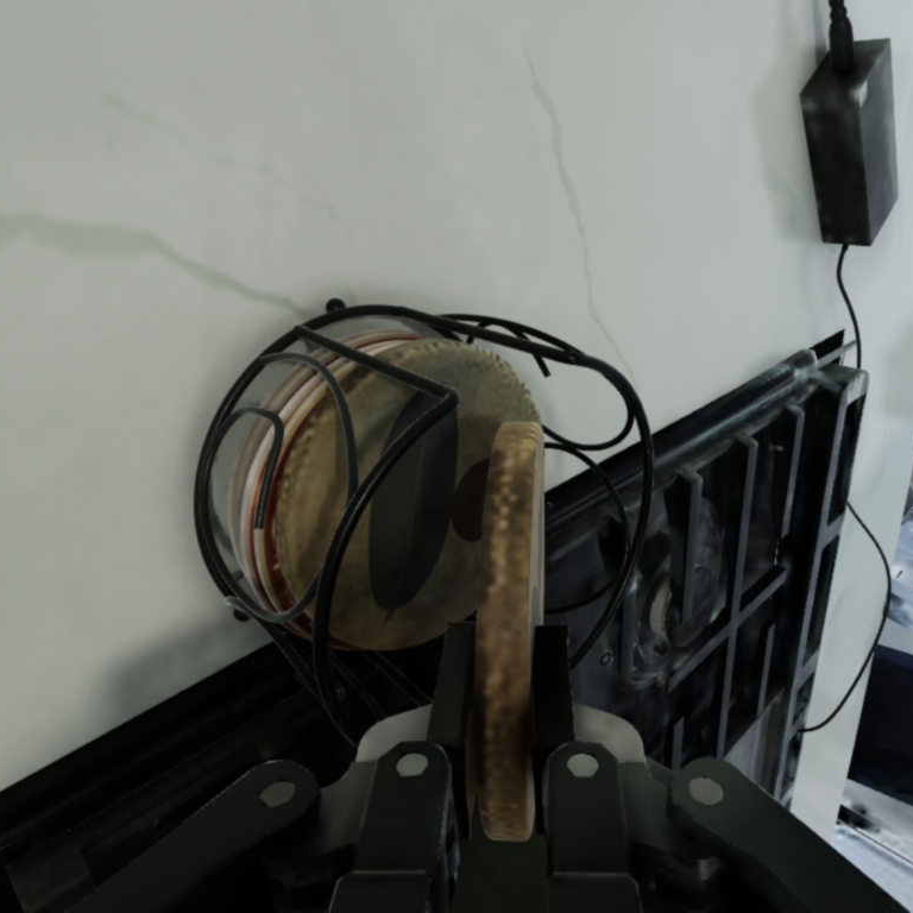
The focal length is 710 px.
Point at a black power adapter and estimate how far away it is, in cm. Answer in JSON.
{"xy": [857, 107], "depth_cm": 38.7}
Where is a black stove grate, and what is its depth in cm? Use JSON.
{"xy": [788, 423], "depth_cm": 45.3}
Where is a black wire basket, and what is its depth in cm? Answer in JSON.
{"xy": [320, 663], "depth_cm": 15.0}
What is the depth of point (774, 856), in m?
0.10
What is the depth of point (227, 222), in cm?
19.0
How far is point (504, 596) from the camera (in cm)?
13.3
